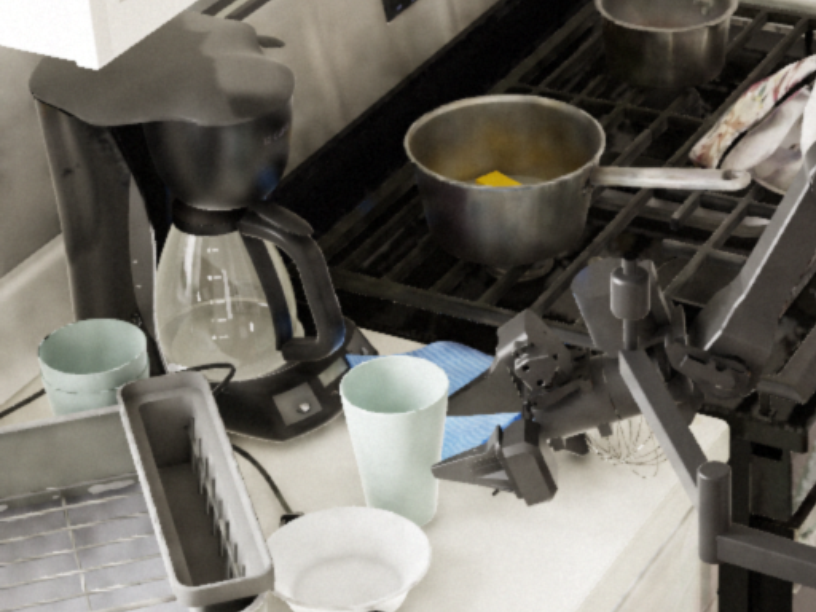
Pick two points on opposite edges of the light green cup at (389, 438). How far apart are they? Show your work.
True size ≈ 7.6 cm
Edges: (350, 434), (442, 444)
Apparent size = √((442 − 350)² + (444 − 434)²) = 93 px
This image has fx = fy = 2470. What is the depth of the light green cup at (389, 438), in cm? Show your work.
Distance from the camera = focal length × true size ÷ apparent size = 2470 × 7.6 ÷ 93 = 201.8 cm
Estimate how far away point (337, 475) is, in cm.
213.0
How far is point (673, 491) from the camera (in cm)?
210.7
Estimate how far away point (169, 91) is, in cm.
207.1
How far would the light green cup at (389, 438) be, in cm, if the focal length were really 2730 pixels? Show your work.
Distance from the camera = focal length × true size ÷ apparent size = 2730 × 7.6 ÷ 93 = 223.1 cm
